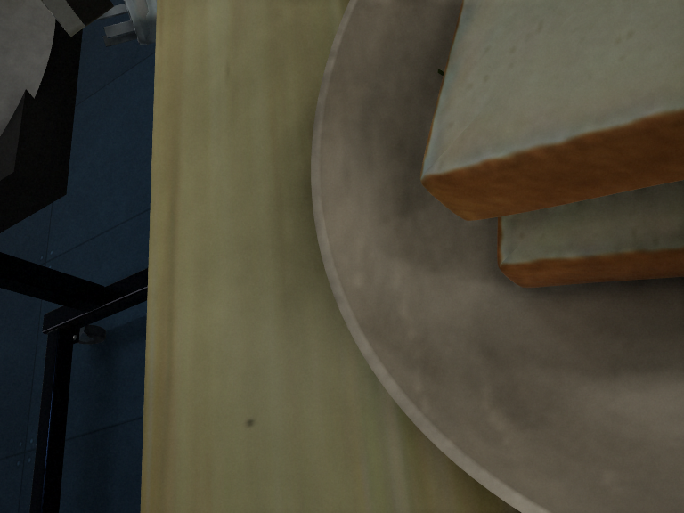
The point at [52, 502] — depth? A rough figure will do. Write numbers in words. One hundred seventeen centimetres.
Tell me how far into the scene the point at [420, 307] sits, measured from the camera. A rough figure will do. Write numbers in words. Seventeen centimetres.
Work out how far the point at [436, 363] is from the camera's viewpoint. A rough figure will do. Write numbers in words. Sixteen centimetres.
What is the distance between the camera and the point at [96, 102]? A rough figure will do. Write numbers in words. One hundred seventy-nine centimetres.
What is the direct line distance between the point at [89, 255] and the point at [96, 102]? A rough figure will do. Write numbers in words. Forty-nine centimetres.
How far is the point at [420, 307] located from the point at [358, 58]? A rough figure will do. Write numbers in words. Eight centimetres.
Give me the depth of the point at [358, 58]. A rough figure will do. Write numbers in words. Twenty centimetres.
